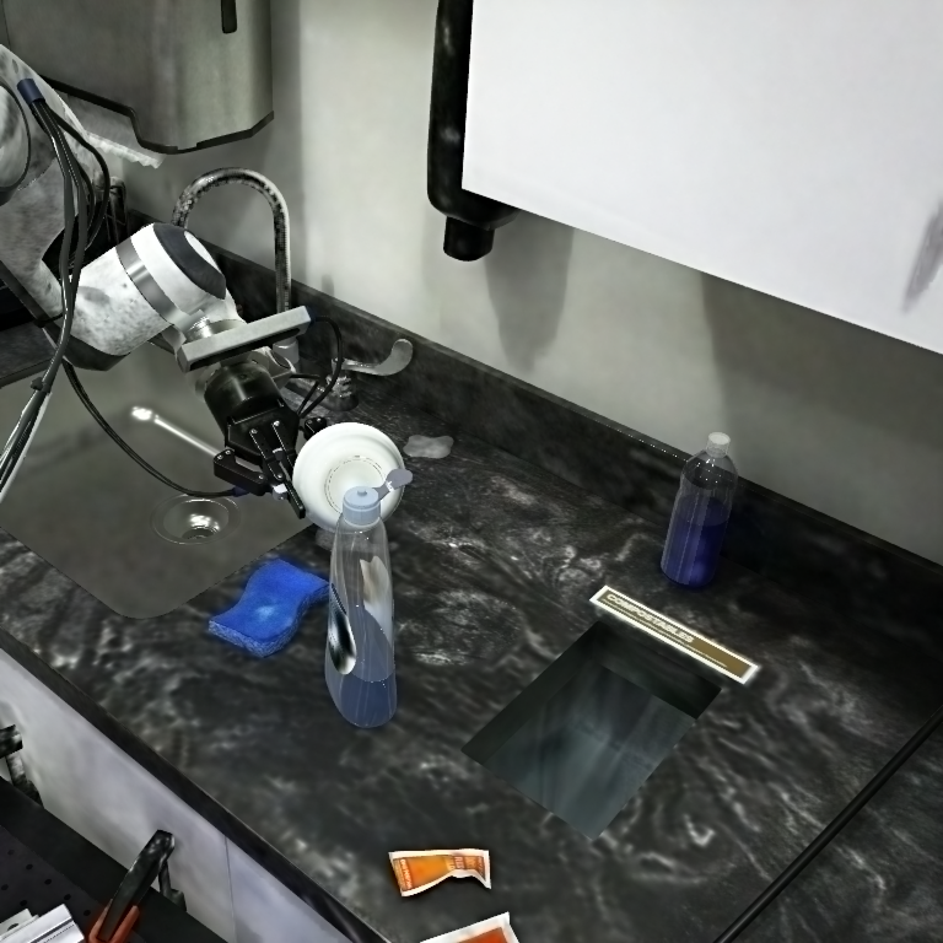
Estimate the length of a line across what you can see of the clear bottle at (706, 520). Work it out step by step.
True size ≈ 5.8 cm
Endpoints: (671, 512), (726, 525)
Apparent size = sqrt((726 - 671)^2 + (525 - 512)^2) = 57 px
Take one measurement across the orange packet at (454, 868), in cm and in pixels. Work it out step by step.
True size ≈ 7.7 cm
Endpoints: (395, 874), (489, 865)
Apparent size = sqrt((489 - 395)^2 + (874 - 865)^2) = 94 px
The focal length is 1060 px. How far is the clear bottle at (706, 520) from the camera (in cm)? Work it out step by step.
Depth = focal length * true size / apparent size = 1060 * 5.8 / 57 = 107.9 cm
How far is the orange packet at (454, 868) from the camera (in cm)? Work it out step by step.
Depth = focal length * true size / apparent size = 1060 * 7.7 / 94 = 86.8 cm
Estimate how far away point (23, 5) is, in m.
1.31
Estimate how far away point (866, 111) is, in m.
0.61
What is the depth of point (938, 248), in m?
0.62
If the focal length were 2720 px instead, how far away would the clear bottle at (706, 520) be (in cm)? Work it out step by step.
Depth = focal length * true size / apparent size = 2720 * 5.8 / 57 = 276.8 cm
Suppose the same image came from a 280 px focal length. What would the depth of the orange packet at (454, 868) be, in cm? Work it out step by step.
Depth = focal length * true size / apparent size = 280 * 7.7 / 94 = 22.9 cm
